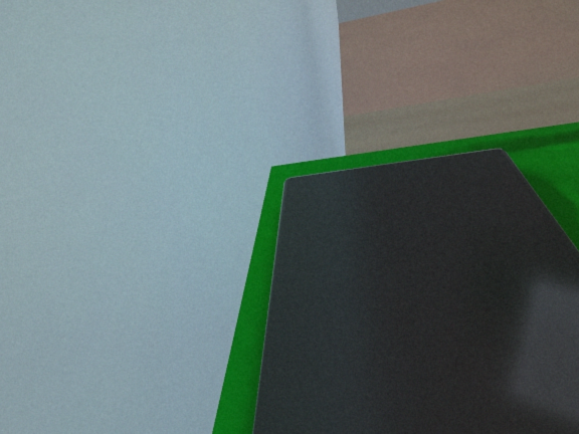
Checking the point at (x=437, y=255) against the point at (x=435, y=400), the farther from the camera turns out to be the point at (x=437, y=255).
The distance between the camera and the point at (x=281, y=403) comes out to 0.096 metres.
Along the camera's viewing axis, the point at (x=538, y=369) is 0.089 metres out.
